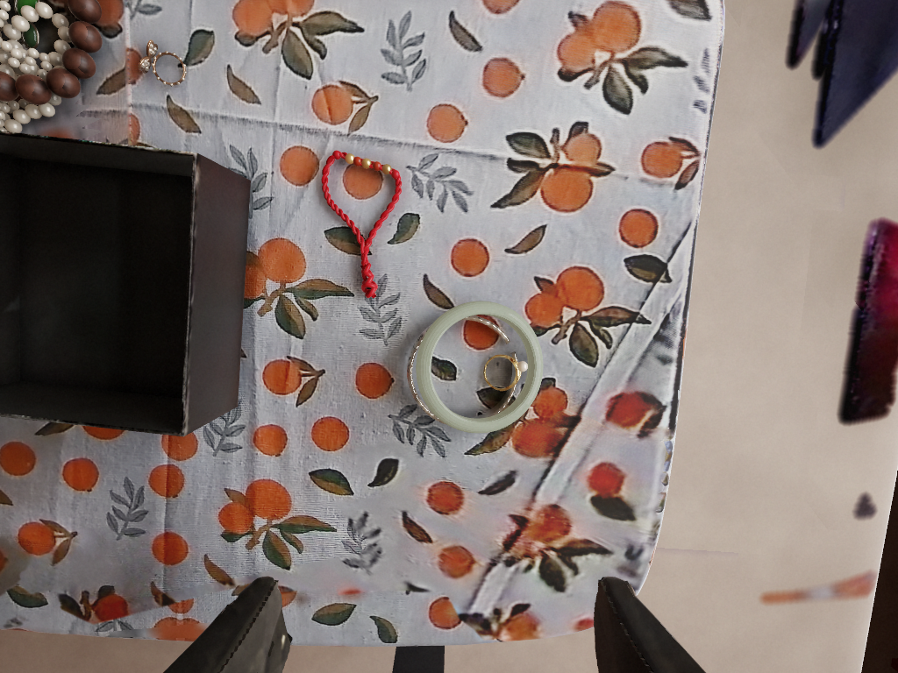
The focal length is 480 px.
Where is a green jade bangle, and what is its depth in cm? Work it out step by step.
Pixel: (449, 415)
Endpoints: (479, 300), (479, 432)
Apparent span = 432 - 300 = 132 px
Actual span ≈ 7.3 cm
Depth = focal length * actual span / apparent span = 480 * 7.3 / 132 = 26.5 cm
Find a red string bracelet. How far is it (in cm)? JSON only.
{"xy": [339, 154], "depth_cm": 26.3}
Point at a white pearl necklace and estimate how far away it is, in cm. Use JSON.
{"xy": [33, 53], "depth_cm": 25.2}
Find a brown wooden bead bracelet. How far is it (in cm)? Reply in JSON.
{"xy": [79, 66], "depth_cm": 25.1}
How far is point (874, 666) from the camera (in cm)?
114.9
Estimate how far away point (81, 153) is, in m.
0.23
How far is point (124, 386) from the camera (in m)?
0.28
